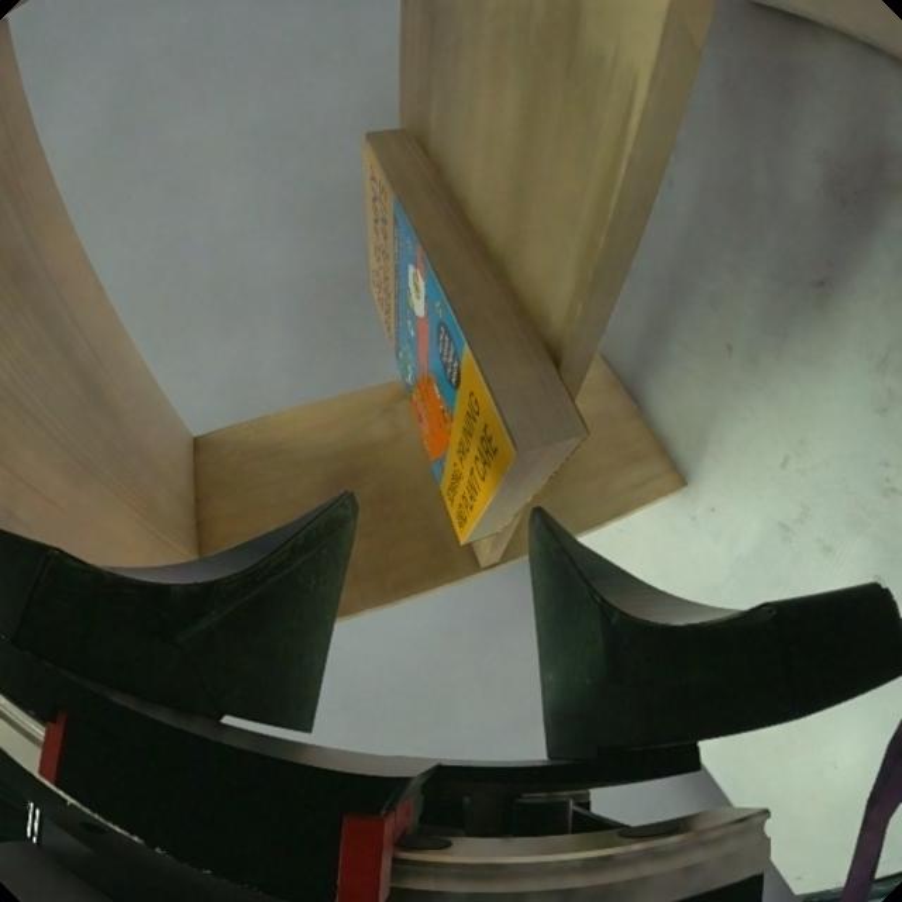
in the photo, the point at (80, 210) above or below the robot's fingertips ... above
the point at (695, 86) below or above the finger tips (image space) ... above
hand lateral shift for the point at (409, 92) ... left by 3 centimetres
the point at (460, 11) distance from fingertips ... 18 centimetres
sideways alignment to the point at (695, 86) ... right by 16 centimetres
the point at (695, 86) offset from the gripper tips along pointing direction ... 26 centimetres
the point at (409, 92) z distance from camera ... 17 centimetres
